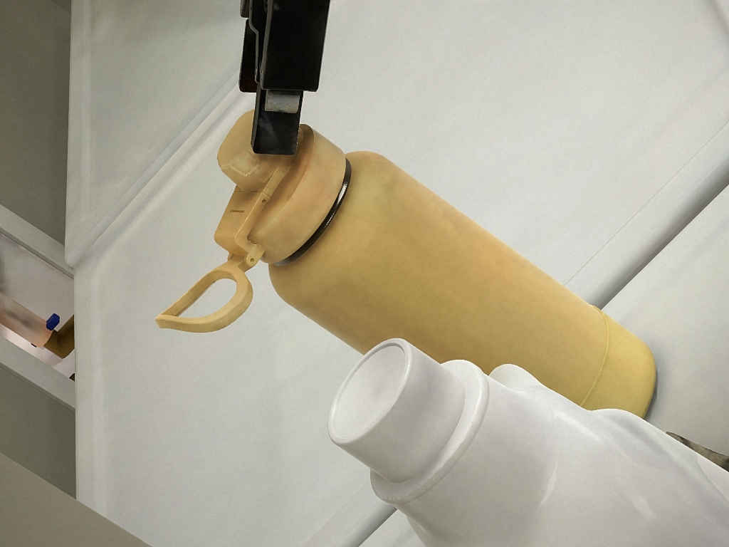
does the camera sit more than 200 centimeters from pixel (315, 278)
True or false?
false
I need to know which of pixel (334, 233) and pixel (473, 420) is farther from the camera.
Pixel (334, 233) is the farther one.
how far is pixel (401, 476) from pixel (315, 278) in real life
I'd say 35.7 centimeters.
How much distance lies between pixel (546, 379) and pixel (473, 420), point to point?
Roughly 40.8 centimeters.
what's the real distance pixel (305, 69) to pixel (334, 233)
Roughly 10.7 centimeters in a straight line.
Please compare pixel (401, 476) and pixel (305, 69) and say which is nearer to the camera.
Pixel (401, 476) is in front.
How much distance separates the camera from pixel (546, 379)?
Pixel (546, 379) sits about 129.8 centimeters away.
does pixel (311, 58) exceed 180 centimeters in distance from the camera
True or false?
false
